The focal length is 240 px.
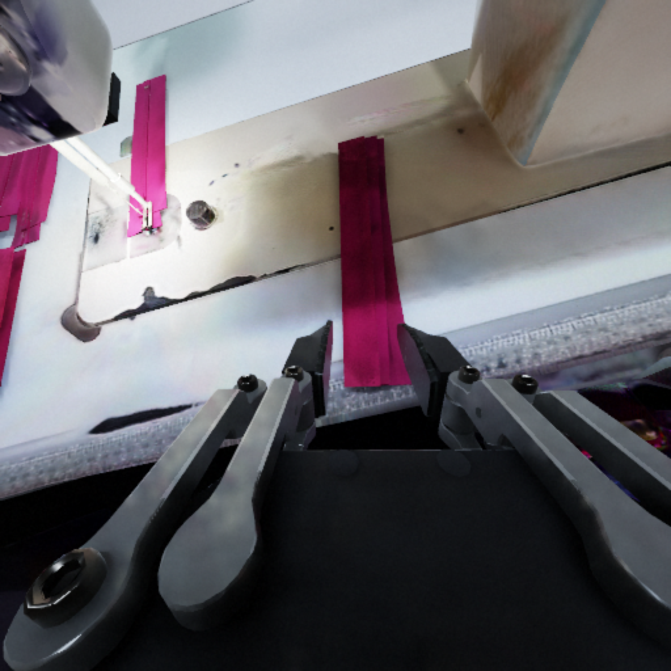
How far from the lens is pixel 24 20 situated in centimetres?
9.1

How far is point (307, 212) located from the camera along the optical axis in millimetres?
199

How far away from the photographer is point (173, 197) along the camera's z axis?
0.738 ft

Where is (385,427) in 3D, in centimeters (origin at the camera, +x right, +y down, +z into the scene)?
(17.7, 32.4, 84.6)

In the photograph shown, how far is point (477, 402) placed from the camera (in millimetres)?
59

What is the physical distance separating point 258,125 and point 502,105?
21.2cm

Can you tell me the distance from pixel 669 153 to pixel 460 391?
270mm

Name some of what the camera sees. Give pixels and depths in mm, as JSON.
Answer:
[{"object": "white sewing machine", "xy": [594, 84], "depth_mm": 134}, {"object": "pink zipper", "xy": [17, 265], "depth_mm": 225}, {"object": "pink cloth strip", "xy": [361, 308], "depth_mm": 162}]

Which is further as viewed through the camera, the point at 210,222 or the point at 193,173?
the point at 193,173

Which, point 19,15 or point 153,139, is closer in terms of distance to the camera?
point 19,15

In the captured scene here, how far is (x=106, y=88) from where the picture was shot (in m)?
0.133

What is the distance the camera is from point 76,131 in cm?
12.7

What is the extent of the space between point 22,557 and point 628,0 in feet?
4.353

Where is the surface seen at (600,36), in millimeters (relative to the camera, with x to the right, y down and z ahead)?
(126, -142, 114)

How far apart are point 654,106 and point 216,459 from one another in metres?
1.150

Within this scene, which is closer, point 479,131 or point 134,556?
point 134,556

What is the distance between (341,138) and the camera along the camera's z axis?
218 mm

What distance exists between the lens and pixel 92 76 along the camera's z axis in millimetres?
123
